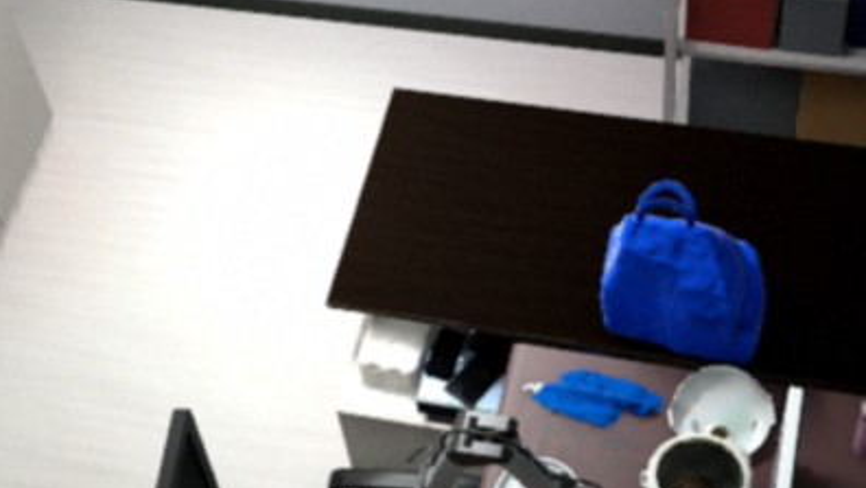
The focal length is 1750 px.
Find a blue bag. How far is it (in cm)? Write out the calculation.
Position in the image: (672, 281)
Opposite edges: (608, 252), (762, 286)
Size in pixels = √((762 - 608)² + (286 - 252)²) = 158 px
Actual size ≈ 33.8 cm
Distance = focal length × actual size / size in pixels = 1750 × 33.8 / 158 = 374.4 cm
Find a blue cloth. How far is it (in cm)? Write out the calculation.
Position in the image: (598, 390)
Opposite edges: (537, 383), (651, 413)
Size in pixels = √((651 - 537)² + (413 - 383)²) = 118 px
Actual size ≈ 25.7 cm
Distance = focal length × actual size / size in pixels = 1750 × 25.7 / 118 = 381.1 cm
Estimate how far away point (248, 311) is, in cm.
502.6
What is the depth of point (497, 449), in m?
3.369
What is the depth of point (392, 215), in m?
4.214
